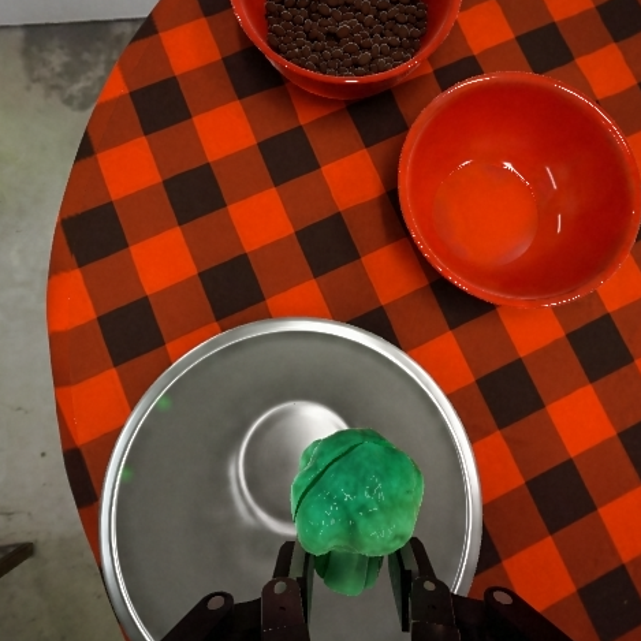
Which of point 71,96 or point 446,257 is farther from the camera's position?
point 71,96

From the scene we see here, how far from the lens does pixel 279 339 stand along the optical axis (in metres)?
0.208

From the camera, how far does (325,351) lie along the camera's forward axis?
9.03 inches

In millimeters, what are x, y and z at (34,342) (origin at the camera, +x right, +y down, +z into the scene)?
(-764, 51, 1028)

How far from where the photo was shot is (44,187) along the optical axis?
1043 millimetres

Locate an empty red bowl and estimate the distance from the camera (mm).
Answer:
[522,190], 278 mm

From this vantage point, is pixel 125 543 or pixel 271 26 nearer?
pixel 125 543

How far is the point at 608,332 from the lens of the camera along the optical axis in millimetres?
275

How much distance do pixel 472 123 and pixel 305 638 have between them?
11.96 inches

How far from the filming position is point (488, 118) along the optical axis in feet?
0.842

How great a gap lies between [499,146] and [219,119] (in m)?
0.226

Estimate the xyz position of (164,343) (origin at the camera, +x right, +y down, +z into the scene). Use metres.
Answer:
(-0.114, 0.015, 0.279)

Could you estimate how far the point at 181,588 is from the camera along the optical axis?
22.3 cm

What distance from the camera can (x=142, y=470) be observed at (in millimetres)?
213

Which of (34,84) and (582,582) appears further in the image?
(34,84)

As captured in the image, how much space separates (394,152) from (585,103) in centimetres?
13.2

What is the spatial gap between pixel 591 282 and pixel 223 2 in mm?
358

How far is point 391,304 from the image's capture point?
0.278 meters
